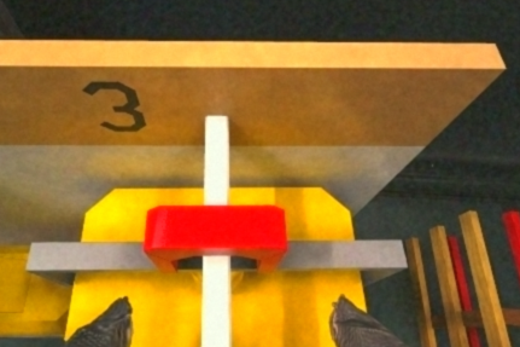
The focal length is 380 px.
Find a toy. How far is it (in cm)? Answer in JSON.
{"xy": [250, 241], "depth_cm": 10.2}
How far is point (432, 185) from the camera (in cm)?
31.9
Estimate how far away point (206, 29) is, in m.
0.20
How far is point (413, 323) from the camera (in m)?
0.29
